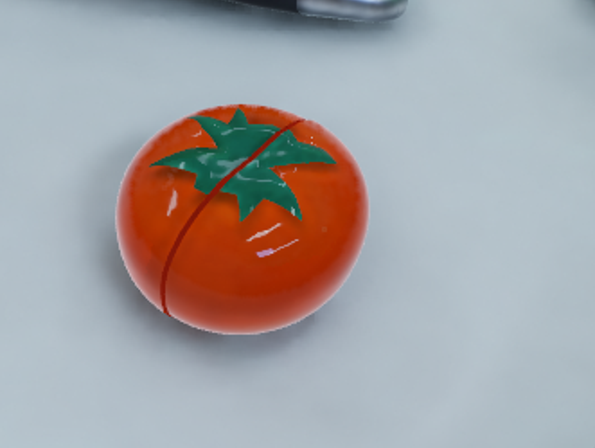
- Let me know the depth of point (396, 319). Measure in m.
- 0.259 metres
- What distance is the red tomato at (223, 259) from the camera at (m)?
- 0.218 metres
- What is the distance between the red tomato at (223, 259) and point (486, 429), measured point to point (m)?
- 0.076 metres
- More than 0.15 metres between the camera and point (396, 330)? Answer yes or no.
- yes
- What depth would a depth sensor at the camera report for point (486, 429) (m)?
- 0.240 metres
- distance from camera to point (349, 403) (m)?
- 0.243 metres
